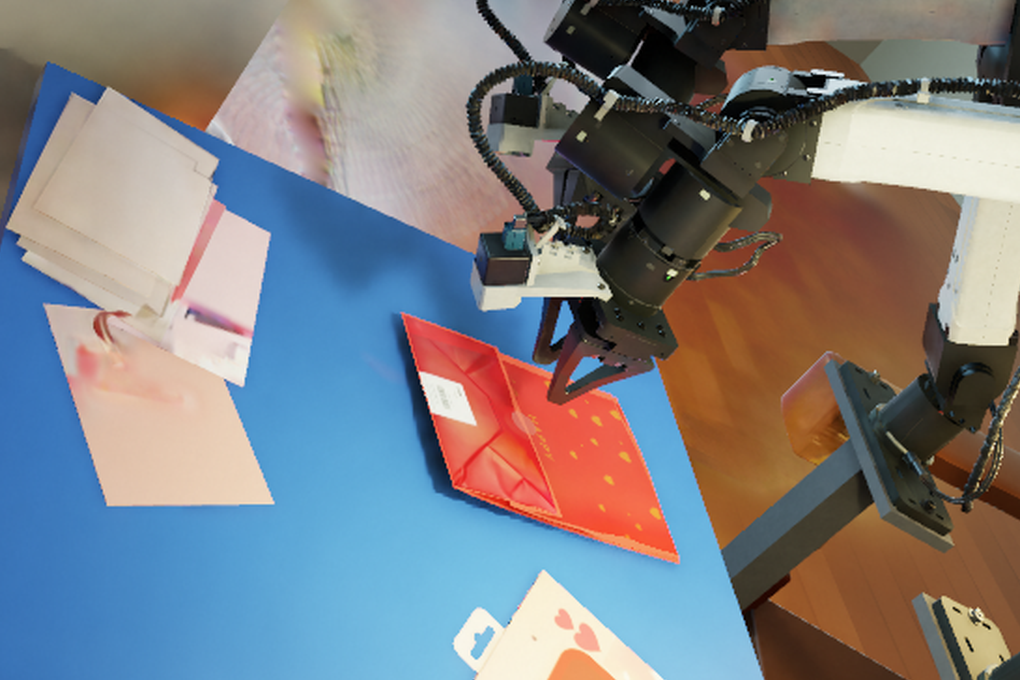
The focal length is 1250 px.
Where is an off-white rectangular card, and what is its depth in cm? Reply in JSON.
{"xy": [122, 174], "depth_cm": 89.0}
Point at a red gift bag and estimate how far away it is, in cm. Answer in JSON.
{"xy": [574, 467], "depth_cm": 98.0}
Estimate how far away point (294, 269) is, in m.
0.949
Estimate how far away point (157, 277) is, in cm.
84.0
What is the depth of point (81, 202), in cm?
84.1
